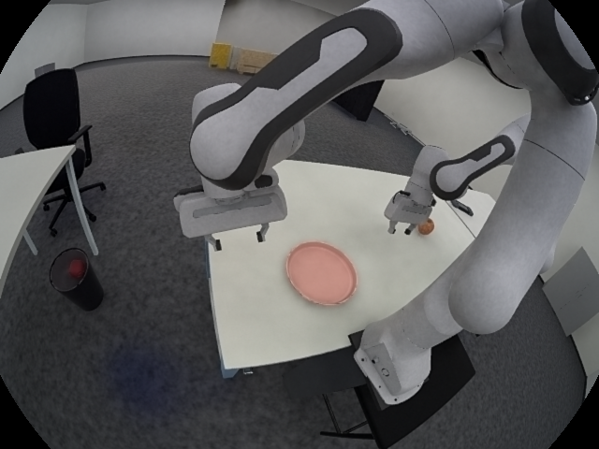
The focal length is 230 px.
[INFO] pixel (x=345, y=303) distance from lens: 563 mm
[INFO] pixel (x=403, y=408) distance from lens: 526 mm
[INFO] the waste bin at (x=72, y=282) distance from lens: 782 mm
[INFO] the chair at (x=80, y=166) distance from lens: 1046 mm
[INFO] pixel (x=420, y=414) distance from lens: 511 mm
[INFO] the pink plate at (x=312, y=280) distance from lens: 581 mm
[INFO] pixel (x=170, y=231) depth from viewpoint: 1444 mm
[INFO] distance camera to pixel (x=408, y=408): 527 mm
